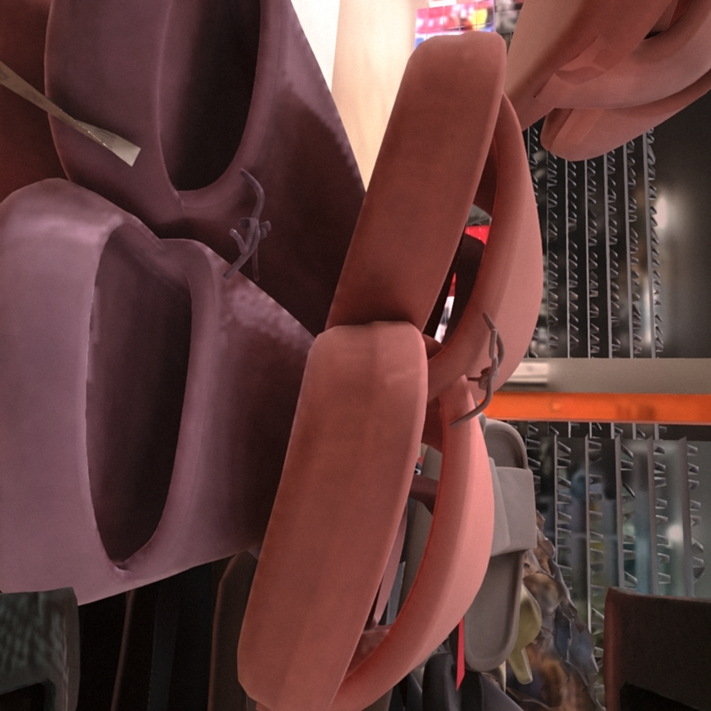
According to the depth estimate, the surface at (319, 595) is 132 mm from the camera.
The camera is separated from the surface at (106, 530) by 164 mm.
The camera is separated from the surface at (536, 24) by 359 mm.
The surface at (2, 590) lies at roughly 143 mm from the camera.
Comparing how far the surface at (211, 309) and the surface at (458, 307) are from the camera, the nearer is the surface at (211, 309).
